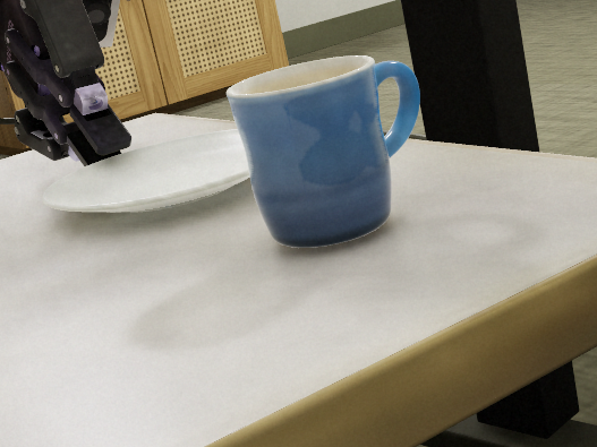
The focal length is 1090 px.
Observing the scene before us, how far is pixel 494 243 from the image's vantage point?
406 mm

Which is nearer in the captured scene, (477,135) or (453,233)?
(453,233)

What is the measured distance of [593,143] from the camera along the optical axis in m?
2.196

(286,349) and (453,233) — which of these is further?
(453,233)

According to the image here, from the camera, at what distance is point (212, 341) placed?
1.224ft

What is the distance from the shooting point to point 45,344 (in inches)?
15.99

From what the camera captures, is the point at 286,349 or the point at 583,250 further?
the point at 583,250

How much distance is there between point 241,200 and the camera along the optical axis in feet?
1.798

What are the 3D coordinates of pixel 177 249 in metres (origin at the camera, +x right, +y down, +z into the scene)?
(-0.054, 0.012, 0.489)

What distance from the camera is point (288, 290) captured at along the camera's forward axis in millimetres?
406

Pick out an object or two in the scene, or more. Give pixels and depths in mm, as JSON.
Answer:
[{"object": "white plate", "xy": [148, 190], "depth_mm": 585}, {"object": "blue cup", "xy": [292, 120], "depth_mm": 422}]

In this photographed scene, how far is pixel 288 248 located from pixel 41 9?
257mm

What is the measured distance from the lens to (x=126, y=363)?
0.370m

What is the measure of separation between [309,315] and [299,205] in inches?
2.74

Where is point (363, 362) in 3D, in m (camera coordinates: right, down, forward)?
(0.020, 0.042, 0.329)

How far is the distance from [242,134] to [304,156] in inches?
1.18

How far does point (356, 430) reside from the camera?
323 millimetres

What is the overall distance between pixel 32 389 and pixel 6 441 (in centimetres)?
3.7
